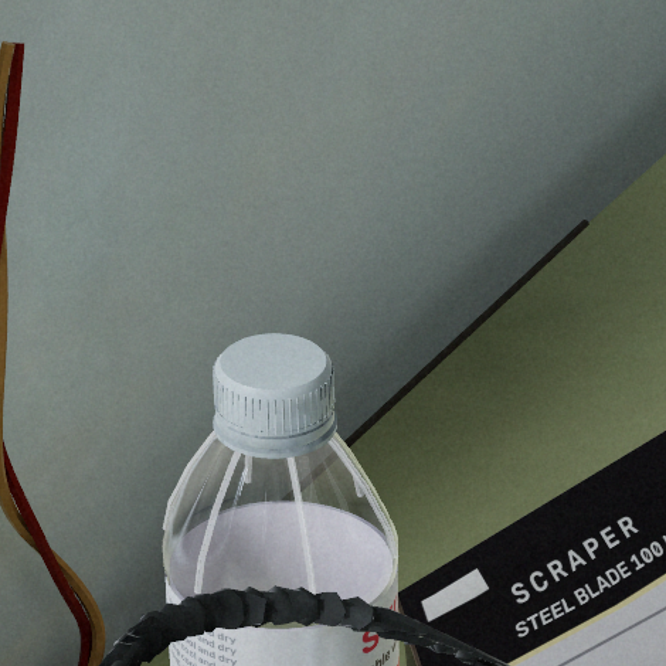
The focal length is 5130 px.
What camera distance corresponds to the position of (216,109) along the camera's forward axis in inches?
64.51

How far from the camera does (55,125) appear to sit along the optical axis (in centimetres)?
154.8

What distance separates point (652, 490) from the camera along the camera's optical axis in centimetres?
164.3

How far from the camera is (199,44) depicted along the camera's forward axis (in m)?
1.617

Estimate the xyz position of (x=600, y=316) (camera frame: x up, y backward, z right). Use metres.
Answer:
(0.006, -1.801, 0.094)

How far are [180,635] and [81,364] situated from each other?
1.356ft

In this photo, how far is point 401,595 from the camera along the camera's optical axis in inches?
62.32

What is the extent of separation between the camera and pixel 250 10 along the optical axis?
64.65 inches

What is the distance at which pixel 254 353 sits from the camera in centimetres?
134.9

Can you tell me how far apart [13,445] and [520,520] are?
0.165 metres

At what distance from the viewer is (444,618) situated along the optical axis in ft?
5.192

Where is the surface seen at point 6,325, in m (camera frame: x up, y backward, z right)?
(0.002, -1.516, -0.096)

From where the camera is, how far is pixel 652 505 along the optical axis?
163.9cm

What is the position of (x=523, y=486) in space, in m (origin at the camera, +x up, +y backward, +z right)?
(-0.051, -1.708, 0.063)
